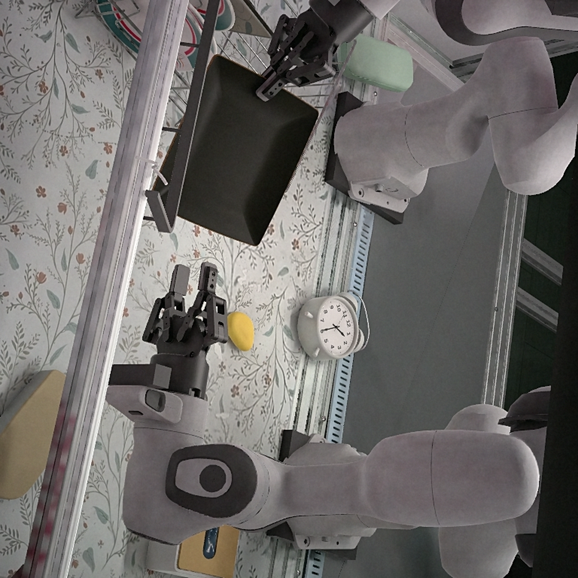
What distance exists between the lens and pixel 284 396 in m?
2.026

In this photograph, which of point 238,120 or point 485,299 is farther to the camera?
point 485,299

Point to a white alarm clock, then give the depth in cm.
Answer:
(330, 333), 206.0 cm

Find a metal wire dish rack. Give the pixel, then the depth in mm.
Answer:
(119,11), 1686 mm

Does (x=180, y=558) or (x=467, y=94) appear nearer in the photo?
(x=180, y=558)

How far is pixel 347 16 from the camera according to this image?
154.9 centimetres

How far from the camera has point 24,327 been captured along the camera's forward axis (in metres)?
1.656

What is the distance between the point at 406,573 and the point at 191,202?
92.8 cm

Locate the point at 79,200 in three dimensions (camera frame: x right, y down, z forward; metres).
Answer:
(-0.292, -0.123, 1.746)

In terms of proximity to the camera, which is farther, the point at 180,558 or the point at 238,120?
the point at 180,558

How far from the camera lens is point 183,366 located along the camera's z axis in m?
1.538

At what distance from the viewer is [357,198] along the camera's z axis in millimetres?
2180

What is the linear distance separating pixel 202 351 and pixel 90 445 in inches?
15.18

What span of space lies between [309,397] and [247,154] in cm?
56.8

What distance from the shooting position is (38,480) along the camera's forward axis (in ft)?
5.413

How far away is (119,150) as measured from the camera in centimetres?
127.9

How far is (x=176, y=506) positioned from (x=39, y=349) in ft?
1.062

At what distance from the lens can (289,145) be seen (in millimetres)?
1674

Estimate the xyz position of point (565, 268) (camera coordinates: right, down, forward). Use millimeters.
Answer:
(189, -14, 858)
